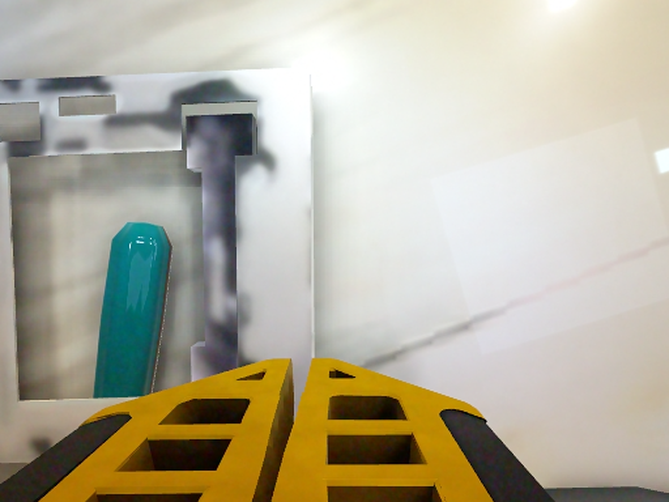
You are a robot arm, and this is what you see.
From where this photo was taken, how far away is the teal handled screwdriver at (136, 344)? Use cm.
The camera is 15.0 centimetres from the teal handled screwdriver at (136, 344).
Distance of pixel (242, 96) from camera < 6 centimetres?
nope
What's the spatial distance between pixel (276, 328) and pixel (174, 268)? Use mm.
Approximately 53 millimetres.
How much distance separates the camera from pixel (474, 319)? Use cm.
Somewhere near 17.0 centimetres.
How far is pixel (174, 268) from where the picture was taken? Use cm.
Approximately 16.9 centimetres.
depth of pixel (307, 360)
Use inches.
It's about 5.8 inches away.
